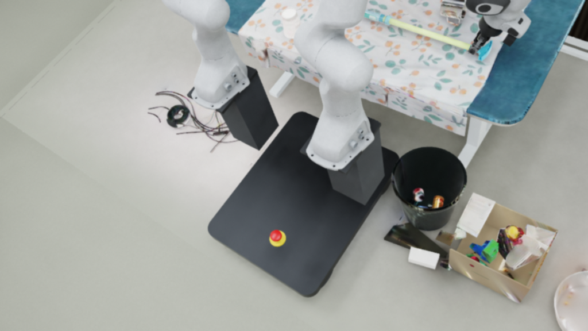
> Say the depth of point (349, 2). In feet, please.
Roughly 3.7 feet
> Is the clear plastic tube at (376, 15) further away from the camera than point (254, 217)? Yes or no?
No
> Does point (255, 264) lie beyond 10 feet of the camera? Yes or no?
No
> Report the point-to-point distance between the bin at (447, 176) and the clear plastic tube at (376, 15). In feet, please.
Roughly 2.3 feet
